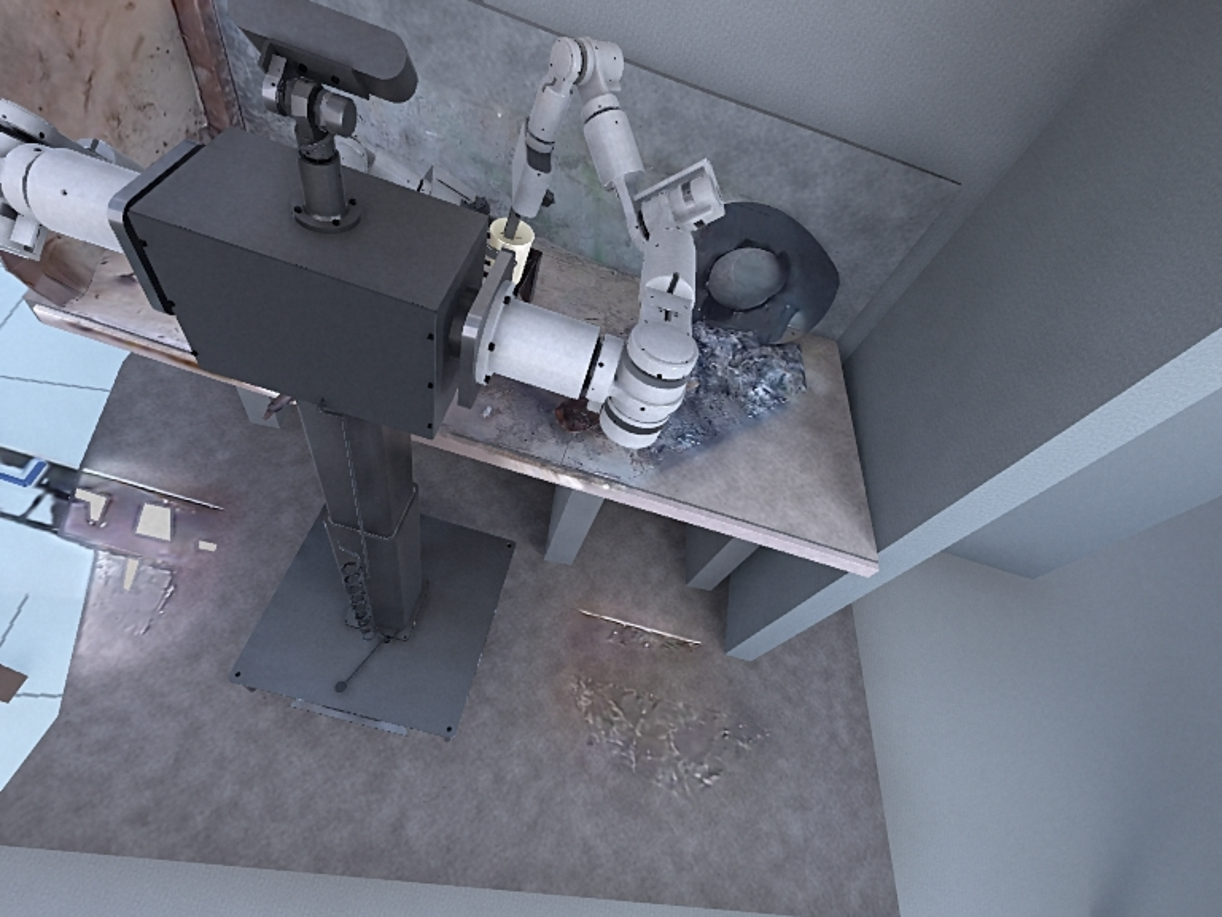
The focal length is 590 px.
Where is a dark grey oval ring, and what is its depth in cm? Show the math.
Pixel: (734, 231)
Opposite edges: (749, 332), (782, 211)
Size in the image = sqrt((782 - 749)^2 + (332 - 211)^2) = 125 px
Real size ≈ 31.8 cm
Depth = focal length * real size / size in the image = 590 * 31.8 / 125 = 150.1 cm
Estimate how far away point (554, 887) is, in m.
1.619
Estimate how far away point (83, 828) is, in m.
1.445
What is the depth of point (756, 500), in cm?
138.8
